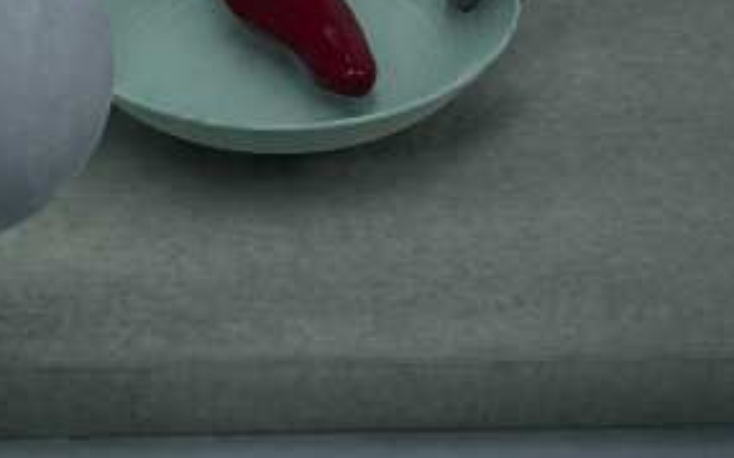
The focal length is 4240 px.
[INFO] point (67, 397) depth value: 1.6 m.
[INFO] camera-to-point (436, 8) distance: 1.8 m.
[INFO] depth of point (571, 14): 1.8 m.
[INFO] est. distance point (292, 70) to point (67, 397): 0.2 m.
